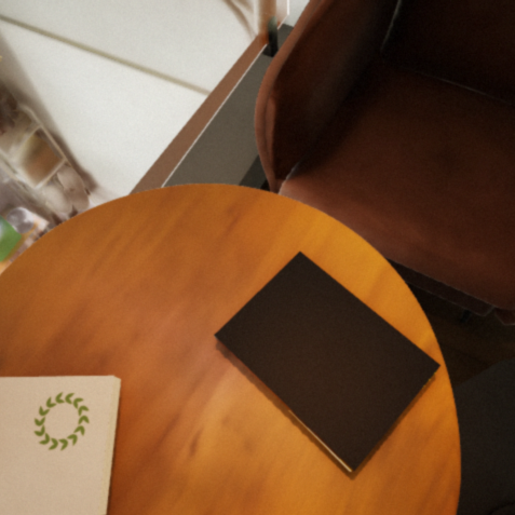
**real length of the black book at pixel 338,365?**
End to end, the black book at pixel 338,365 spans about 0.234 meters.

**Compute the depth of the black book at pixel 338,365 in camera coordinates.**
In camera coordinates, the black book at pixel 338,365 has a depth of 0.615 meters.

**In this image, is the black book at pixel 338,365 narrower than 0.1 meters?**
nope

